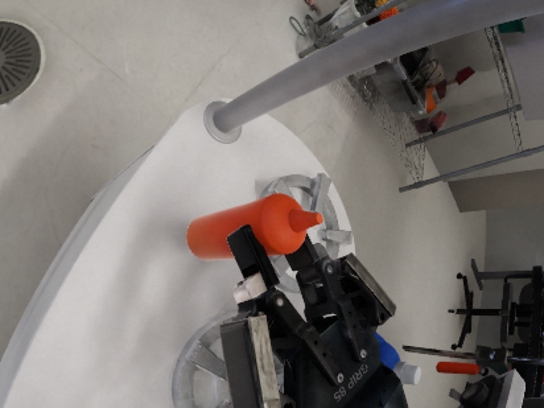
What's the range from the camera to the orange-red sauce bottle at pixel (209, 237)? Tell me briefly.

I'd say 205 millimeters.

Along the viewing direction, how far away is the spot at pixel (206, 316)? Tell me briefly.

260 millimeters from the camera.

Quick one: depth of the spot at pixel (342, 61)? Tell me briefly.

I'd say 191 millimeters.

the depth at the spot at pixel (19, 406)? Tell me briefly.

Depth: 139 millimeters.

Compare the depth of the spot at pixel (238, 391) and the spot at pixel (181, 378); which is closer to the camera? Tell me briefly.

Pretty sure it's the spot at pixel (238, 391).

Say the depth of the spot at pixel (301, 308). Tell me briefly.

Maybe 342 millimeters.

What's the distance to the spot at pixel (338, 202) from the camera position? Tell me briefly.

About 418 millimeters.

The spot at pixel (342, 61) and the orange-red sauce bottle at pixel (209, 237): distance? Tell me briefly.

~144 millimeters

